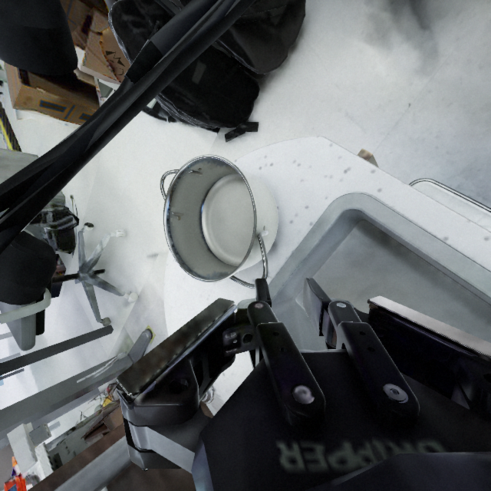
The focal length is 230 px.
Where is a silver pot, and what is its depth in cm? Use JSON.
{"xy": [232, 225], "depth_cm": 29.6}
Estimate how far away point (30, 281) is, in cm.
6.5
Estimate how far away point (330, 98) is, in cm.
74.6
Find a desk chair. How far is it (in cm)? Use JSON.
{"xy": [23, 325], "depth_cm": 115.8}
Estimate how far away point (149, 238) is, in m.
1.352
